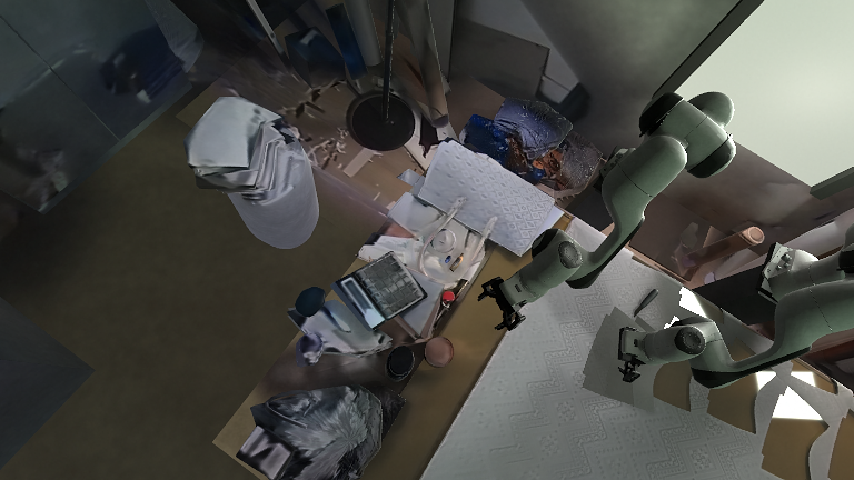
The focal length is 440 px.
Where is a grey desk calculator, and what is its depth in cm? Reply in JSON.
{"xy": [365, 295], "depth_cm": 124.5}
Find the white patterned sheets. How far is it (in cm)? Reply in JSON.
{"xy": [508, 203], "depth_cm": 151.5}
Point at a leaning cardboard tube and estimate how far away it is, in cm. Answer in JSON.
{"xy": [419, 16], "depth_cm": 207.4}
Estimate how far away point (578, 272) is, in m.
1.105
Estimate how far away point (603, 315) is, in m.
1.425
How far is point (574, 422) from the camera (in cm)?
129.7
